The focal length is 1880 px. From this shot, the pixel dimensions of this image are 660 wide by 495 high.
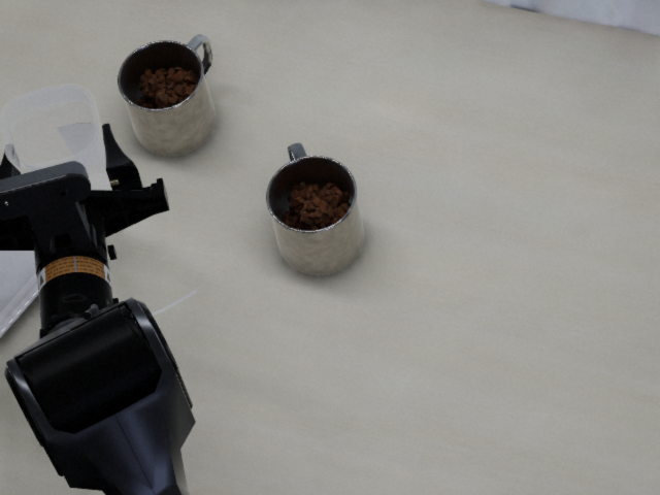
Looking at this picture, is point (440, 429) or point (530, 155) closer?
point (440, 429)

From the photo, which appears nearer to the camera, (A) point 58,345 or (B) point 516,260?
(A) point 58,345

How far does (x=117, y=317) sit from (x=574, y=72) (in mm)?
762

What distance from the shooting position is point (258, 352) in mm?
1680

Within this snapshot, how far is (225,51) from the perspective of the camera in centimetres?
185.6

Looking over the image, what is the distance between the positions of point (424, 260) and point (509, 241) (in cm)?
8.0

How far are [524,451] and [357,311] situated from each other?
0.663 feet

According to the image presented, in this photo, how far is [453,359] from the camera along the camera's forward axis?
1655 millimetres

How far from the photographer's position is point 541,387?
1632mm

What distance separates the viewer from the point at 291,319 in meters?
1.693

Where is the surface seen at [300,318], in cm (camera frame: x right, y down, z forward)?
(-2.6, 6.4, 169.3)

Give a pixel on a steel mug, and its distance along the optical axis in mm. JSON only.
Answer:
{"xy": [169, 129], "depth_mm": 1758}

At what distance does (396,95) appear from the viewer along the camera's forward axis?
5.926 feet

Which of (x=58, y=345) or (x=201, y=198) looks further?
(x=201, y=198)

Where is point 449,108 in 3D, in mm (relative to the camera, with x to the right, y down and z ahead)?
(114, -132, 1792)

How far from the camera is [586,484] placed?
158.2cm

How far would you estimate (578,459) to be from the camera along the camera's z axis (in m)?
1.594

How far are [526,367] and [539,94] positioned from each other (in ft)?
0.956
